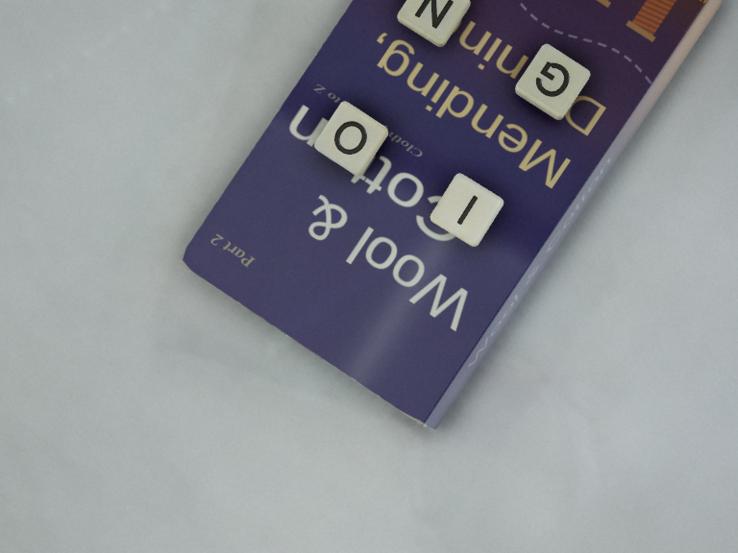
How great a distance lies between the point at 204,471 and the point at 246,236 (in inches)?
3.61

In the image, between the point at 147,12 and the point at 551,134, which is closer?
the point at 551,134

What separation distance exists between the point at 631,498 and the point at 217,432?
0.501ft

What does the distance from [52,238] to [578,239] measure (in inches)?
7.69

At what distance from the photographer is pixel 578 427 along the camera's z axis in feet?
1.594

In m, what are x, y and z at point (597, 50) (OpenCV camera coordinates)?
(0.079, -0.078, 0.463)

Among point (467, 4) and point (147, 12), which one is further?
point (147, 12)

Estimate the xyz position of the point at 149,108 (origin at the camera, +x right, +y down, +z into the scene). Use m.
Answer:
(-0.082, -0.063, 0.500)

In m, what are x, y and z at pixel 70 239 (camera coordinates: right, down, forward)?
(-0.111, -0.014, 0.499)

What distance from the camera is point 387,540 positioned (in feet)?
1.599

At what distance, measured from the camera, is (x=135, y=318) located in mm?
496

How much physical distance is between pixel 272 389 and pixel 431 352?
0.067 m

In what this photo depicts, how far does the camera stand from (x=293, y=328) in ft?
1.519

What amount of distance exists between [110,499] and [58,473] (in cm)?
2.2

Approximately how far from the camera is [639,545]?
0.483 m

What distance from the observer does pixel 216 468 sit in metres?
0.492

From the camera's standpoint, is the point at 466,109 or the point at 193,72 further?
the point at 193,72

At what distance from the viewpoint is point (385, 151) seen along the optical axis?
46.4 cm

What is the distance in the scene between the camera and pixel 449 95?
1.524ft

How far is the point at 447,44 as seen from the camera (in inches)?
18.32

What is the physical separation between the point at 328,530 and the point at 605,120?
178mm
